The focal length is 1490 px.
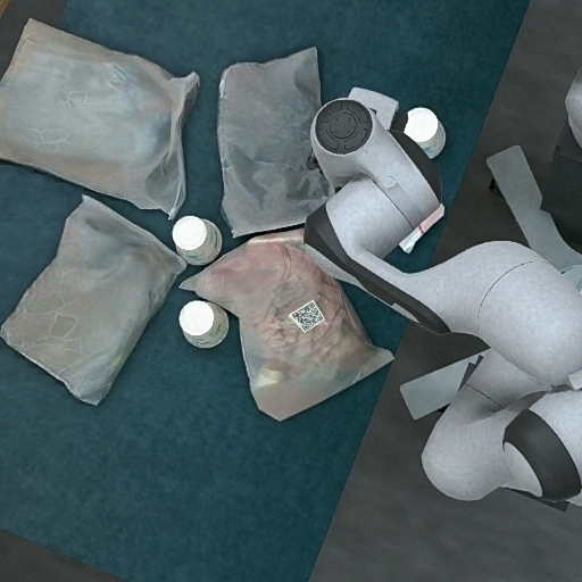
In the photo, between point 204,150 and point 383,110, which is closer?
point 383,110

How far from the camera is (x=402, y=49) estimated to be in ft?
7.654

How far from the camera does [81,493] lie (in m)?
2.295

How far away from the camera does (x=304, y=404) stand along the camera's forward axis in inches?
89.16

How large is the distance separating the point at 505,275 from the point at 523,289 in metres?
0.030

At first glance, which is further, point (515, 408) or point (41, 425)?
point (41, 425)

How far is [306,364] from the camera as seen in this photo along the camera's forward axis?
224.2 cm

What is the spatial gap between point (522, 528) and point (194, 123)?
1.098 meters

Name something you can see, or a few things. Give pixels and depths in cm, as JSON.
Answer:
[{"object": "grey frosted bag", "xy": [109, 266], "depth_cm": 229.6}, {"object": "white paper cup", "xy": [189, 235], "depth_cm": 225.2}, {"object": "pale frosted bag", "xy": [121, 122], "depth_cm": 231.2}]

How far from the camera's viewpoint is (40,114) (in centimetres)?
234.5

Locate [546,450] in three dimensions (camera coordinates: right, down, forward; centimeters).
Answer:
(26.1, 16.3, 152.7)

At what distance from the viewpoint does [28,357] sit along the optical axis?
2.312 meters

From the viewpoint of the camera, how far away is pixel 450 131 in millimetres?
2306

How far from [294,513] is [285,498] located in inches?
1.03

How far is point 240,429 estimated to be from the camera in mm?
2280

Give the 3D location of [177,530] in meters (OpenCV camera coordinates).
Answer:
(-0.172, 0.364, 2.270)

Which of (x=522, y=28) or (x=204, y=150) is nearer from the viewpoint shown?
(x=204, y=150)

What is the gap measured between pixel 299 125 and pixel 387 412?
877mm
